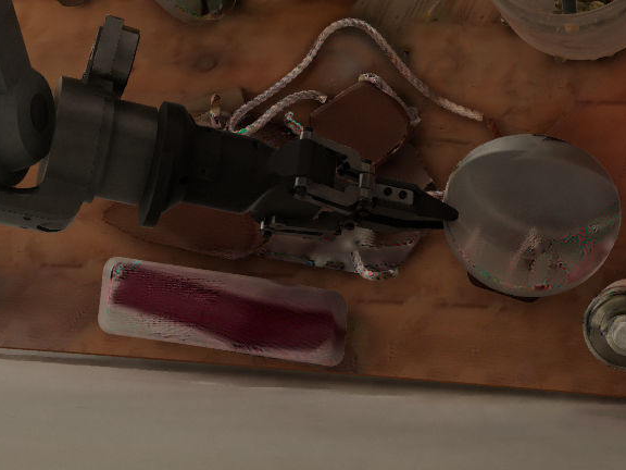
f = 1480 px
Input: Give the depth of the spray can at (611, 326) relative to the camera.
[1] 87.2 centimetres
[2] 19.5 centimetres
[3] 41.3 centimetres
Output: 1
Input: what is distance between the spray can at (611, 326) and the grey round lid at (526, 184)
[1] 12.9 centimetres
[2] 1.9 centimetres
[3] 3.5 centimetres
[4] 6.8 centimetres
Output: 1
Input: Let me know whether the white twisted rope at (336, 25) is farther from the camera than 200 centimetres.
[1] No
[2] Yes
Output: 1
Input: Tell me whether pixel (238, 254) is closer to the camera than pixel (606, 295).
[1] Yes
[2] No
Output: 2
